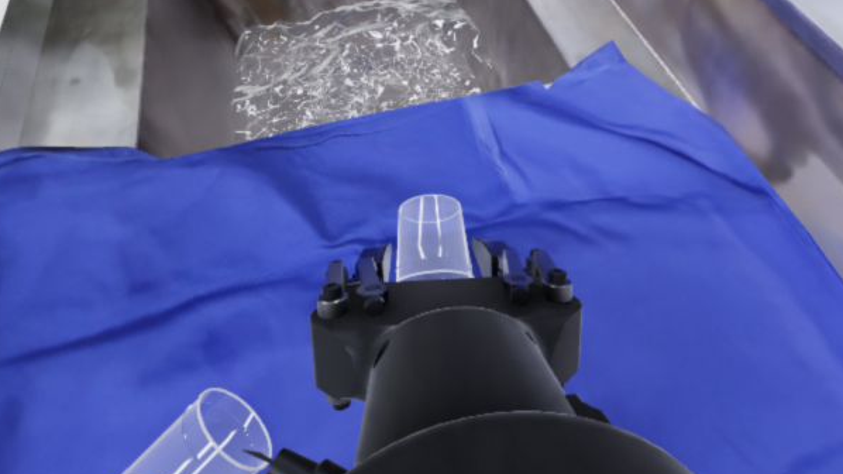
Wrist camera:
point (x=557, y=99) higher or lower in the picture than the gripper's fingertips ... higher
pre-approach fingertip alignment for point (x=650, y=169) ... right by 19 centimeters, up by 5 centimeters
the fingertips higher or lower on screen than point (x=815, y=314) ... higher
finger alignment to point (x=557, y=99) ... right by 12 centimeters, up by 11 centimeters
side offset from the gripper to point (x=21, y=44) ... left by 36 centimeters
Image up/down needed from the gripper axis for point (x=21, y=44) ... up
